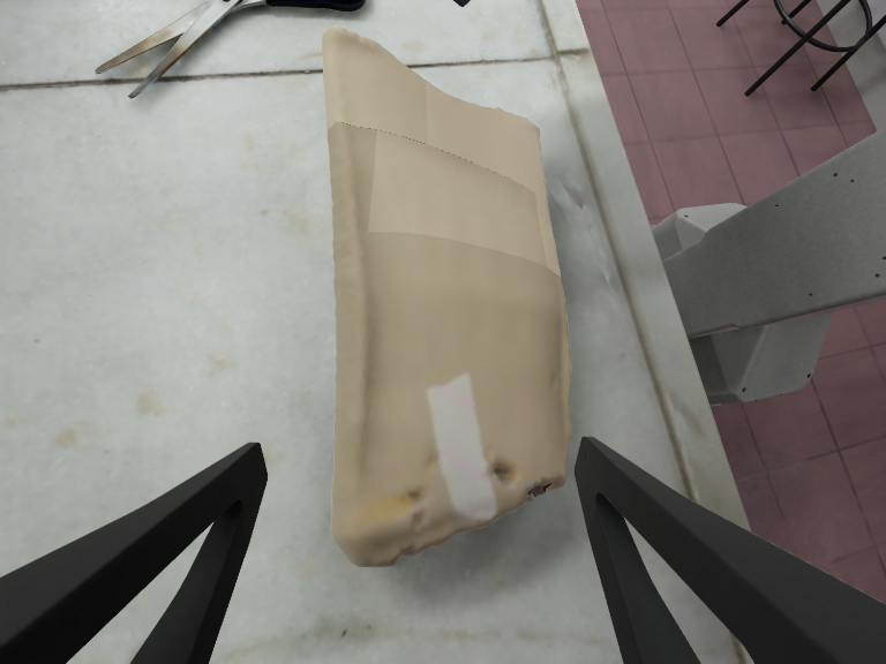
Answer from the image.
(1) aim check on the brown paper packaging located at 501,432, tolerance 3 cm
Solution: no
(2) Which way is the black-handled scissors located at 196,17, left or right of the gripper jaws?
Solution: left
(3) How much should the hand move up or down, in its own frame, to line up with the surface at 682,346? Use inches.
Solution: down: 1.8
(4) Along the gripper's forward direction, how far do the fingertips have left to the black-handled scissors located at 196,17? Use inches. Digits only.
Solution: 9.4
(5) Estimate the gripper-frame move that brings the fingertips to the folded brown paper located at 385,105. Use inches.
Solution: left: 0.7 / up: 3.6 / forward: 4.5
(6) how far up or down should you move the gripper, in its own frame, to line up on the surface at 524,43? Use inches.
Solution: up: 5.5
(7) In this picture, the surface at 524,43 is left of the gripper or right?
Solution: right
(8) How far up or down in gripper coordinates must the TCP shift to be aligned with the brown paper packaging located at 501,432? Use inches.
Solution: down: 1.2
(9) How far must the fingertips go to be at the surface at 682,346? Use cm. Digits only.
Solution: 22.2
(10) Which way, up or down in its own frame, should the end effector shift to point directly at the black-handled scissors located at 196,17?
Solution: up
